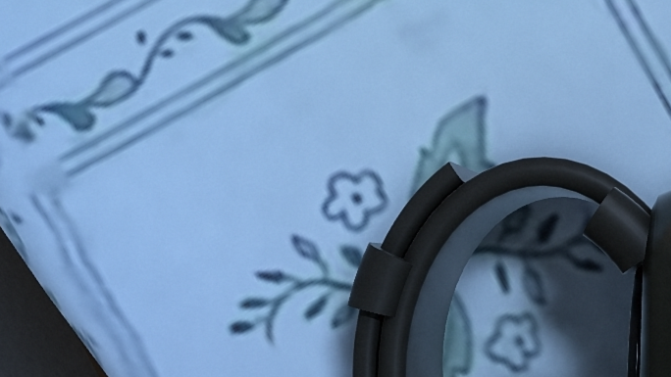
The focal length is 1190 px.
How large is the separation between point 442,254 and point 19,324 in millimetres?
397

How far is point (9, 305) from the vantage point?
507mm

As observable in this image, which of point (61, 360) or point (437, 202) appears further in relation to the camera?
point (61, 360)

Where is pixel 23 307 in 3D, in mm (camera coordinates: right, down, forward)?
(-135, 52, 520)

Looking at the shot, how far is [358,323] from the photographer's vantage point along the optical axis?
0.139 metres

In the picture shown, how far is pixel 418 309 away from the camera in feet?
0.457

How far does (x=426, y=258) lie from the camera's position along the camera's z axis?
136 millimetres

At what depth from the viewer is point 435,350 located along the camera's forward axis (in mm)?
151

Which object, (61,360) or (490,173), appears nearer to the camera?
(490,173)

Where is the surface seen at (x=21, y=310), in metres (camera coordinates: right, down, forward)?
(-0.135, 0.053, 0.516)

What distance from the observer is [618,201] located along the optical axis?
0.128 metres

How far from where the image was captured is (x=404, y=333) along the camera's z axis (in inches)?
5.39

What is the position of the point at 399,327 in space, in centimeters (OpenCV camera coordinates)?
(0.7, 1.6, 13.7)

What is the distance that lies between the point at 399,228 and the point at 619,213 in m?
0.026

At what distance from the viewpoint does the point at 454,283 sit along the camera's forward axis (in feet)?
0.506

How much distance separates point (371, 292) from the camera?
0.136 meters
